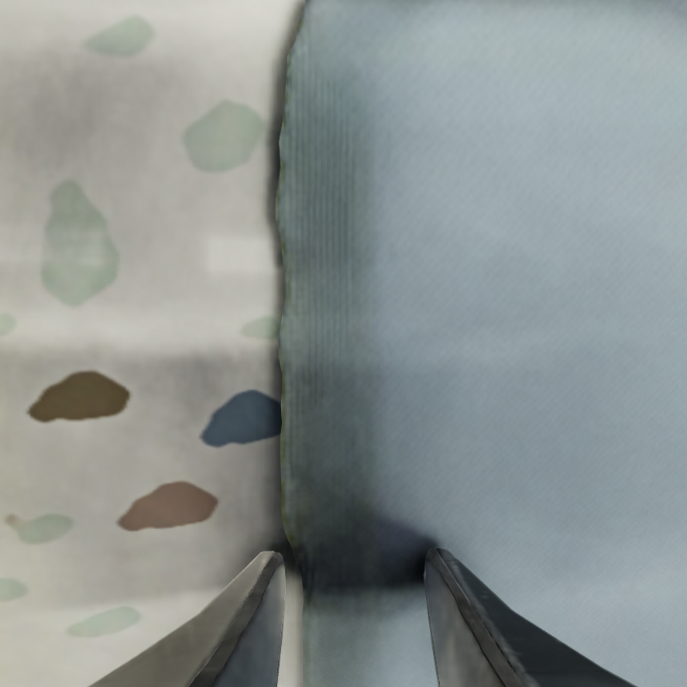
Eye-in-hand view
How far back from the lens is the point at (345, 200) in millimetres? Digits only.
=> 109
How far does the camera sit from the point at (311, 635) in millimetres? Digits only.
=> 148
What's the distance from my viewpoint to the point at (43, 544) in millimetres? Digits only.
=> 134
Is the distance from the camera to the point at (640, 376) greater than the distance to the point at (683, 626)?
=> no
